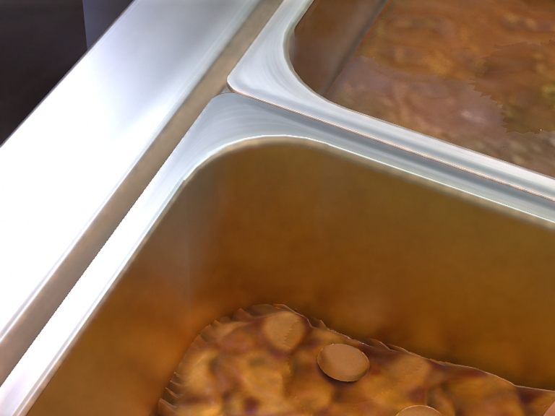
From the viewpoint of this photo, the spot at (x=279, y=224) is 51.4 cm away.
The picture puts the sausage slice at (x=351, y=361) at a depth of 53.4 cm.
Measured from the camera, the spot at (x=102, y=115) is 46.0 cm away.
In camera coordinates, the steel tray at (x=261, y=76) has a depth of 50.0 cm.
